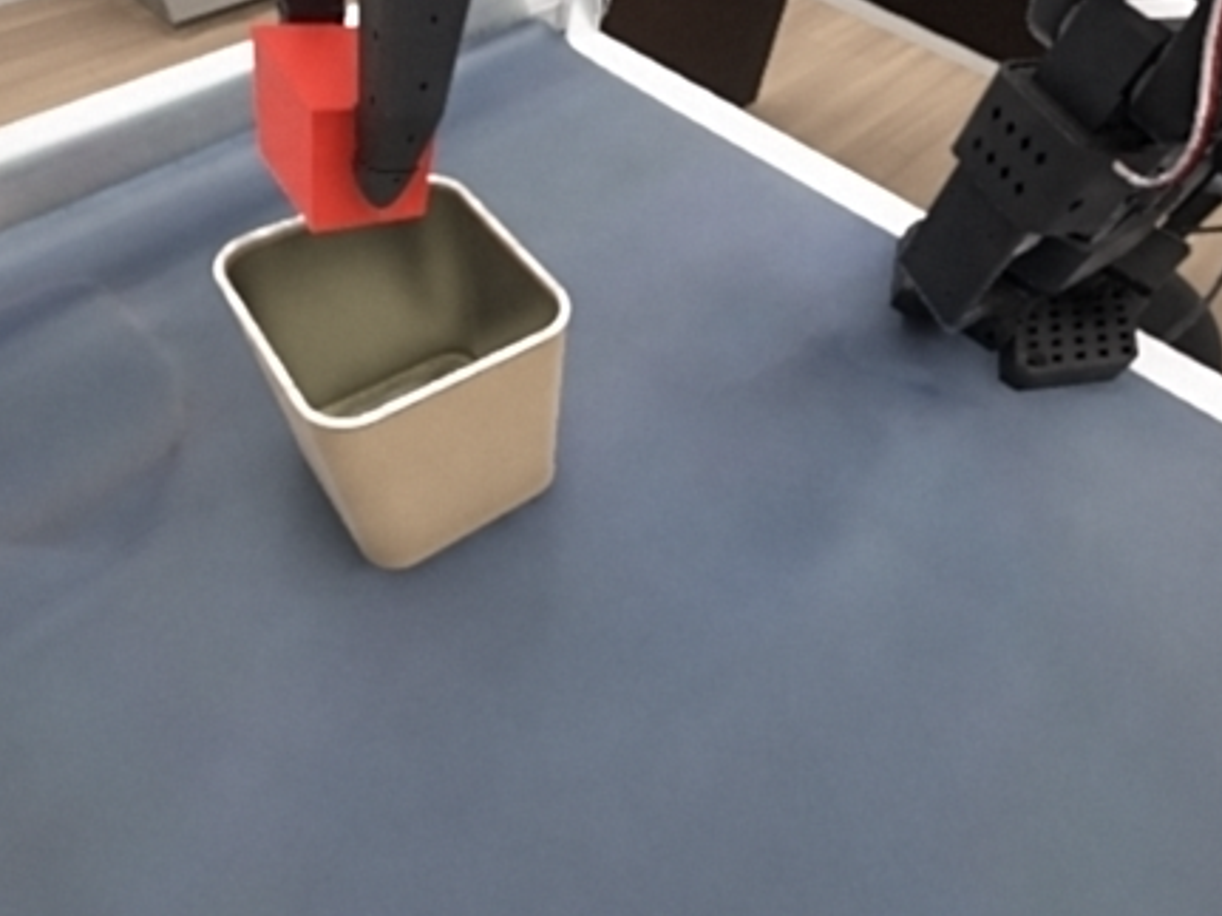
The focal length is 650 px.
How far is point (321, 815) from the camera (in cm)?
17.8
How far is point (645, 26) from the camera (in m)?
1.272
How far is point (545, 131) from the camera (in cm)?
34.8
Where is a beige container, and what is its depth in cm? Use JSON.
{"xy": [449, 319], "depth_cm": 24.3}
